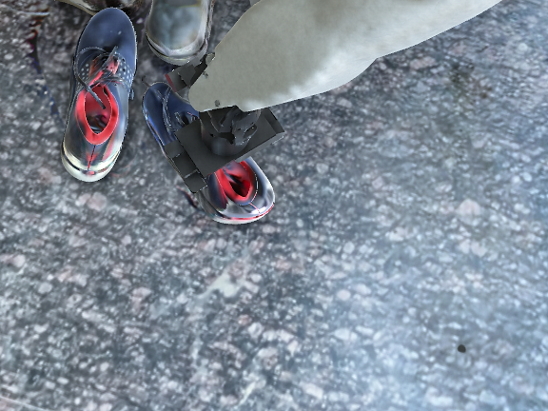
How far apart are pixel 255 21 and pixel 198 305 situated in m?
0.455

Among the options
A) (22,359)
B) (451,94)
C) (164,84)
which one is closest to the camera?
(22,359)

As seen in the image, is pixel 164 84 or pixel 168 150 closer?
pixel 168 150

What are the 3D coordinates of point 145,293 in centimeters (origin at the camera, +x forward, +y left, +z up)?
(100.0, 17.2, -11.7)

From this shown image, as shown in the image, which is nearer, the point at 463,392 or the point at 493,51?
the point at 463,392

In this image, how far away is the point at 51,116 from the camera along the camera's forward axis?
1.048 metres

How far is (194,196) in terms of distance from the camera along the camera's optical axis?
3.413 feet

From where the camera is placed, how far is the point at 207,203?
1011 millimetres

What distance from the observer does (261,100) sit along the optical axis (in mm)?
689

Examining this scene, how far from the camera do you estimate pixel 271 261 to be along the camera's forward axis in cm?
102.8

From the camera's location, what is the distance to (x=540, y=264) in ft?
3.501

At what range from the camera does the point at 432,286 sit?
1042mm

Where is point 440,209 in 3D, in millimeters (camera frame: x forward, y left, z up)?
(1072, -237, -6)

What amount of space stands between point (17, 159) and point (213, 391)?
1.355ft

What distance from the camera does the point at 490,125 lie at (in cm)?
111.4

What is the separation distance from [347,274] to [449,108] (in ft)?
0.975

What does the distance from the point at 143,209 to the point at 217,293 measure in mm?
154
